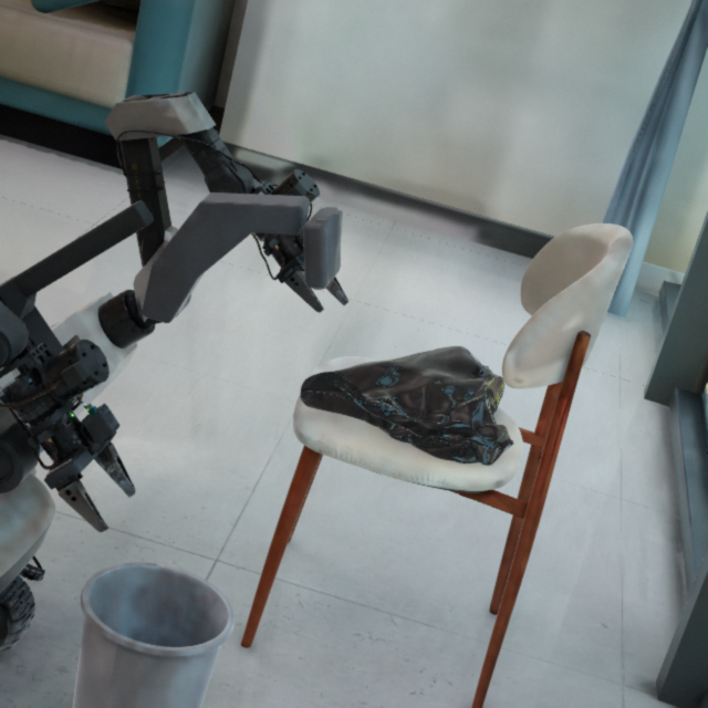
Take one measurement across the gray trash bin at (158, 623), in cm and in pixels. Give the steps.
Real size ≈ 20.8 cm
Edge pixels: (81, 632), (221, 643)
Size in the image = √((221 - 81)² + (643 - 632)²) = 140 px
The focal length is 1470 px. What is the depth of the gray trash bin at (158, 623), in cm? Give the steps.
Distance = focal length · real size / size in the image = 1470 · 20.8 / 140 = 218.4 cm
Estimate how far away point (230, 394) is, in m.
3.482
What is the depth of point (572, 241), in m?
2.561
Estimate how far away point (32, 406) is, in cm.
177.6
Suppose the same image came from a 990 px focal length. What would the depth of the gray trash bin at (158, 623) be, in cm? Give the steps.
Distance = focal length · real size / size in the image = 990 · 20.8 / 140 = 147.1 cm
